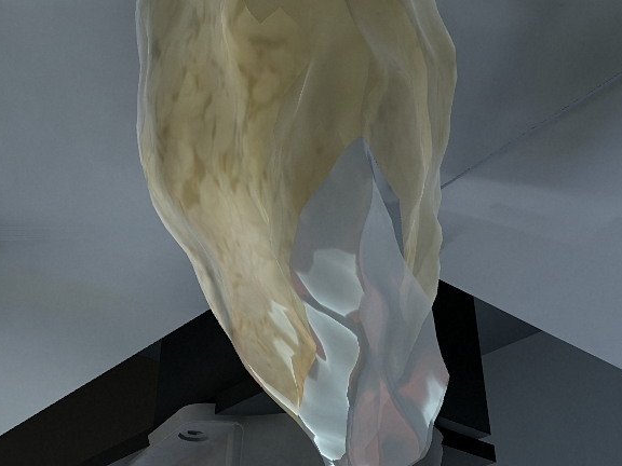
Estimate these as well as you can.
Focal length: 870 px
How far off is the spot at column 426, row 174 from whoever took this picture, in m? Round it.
It's 0.13 meters away.
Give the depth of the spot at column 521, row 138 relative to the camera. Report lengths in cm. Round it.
I'd say 27 centimeters.
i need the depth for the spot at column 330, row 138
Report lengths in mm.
That's 89 millimeters.
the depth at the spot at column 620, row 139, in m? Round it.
Somewhere near 0.27 meters.
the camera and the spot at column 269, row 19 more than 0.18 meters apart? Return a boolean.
false
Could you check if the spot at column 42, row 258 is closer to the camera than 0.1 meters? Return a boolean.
false
